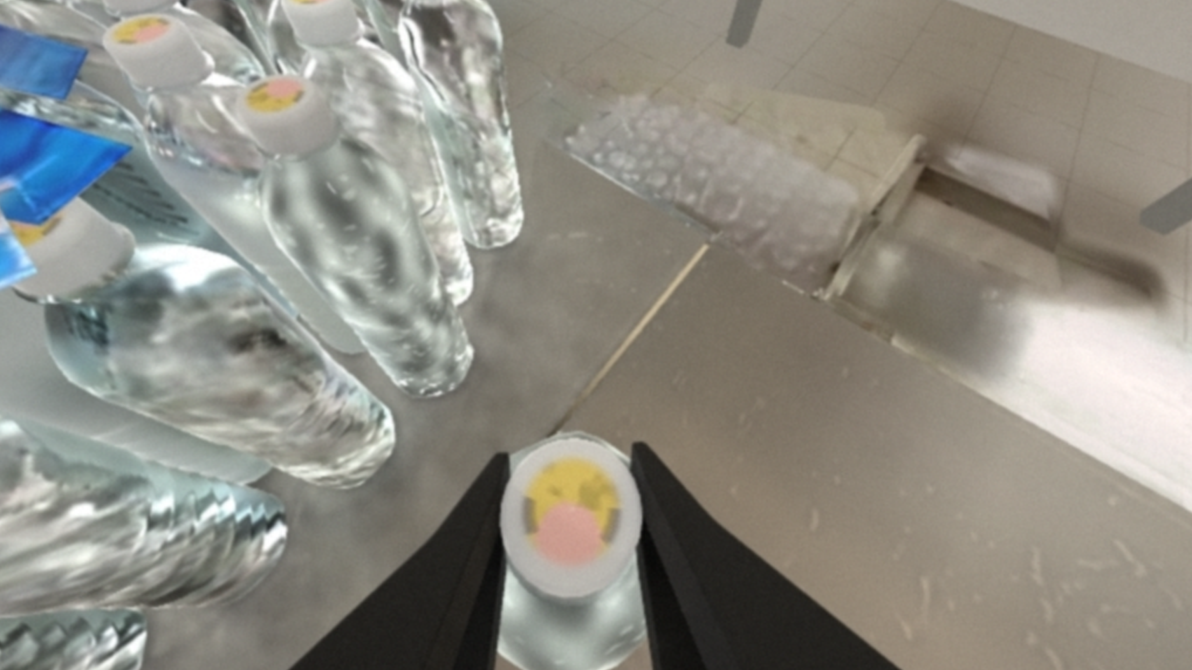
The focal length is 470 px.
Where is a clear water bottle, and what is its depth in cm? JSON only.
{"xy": [351, 218], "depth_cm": 19.2}
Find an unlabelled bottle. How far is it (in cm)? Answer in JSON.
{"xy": [150, 527], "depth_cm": 20.0}
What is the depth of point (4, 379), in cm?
16.8
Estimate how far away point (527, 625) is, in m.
0.108
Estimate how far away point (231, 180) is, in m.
0.214
